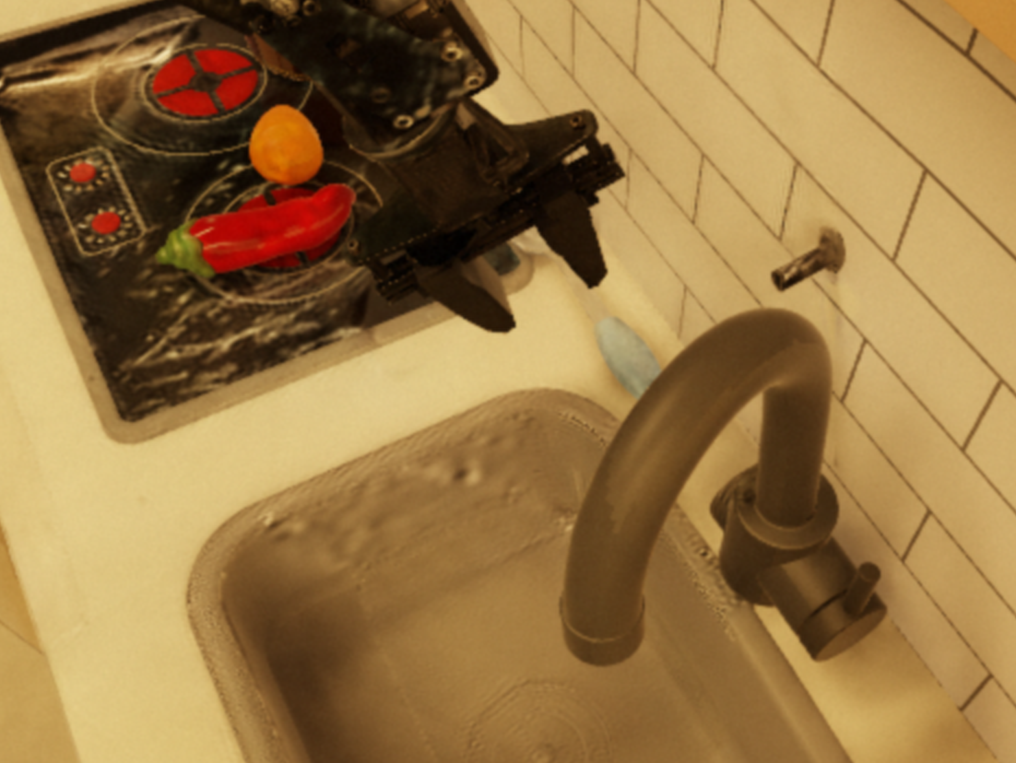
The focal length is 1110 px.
the orange toy vegetable at 291,160 width (real) ... 3.3 cm
nearer item, the orange toy vegetable at 291,160 vs the tap lever at 846,621 ... the tap lever
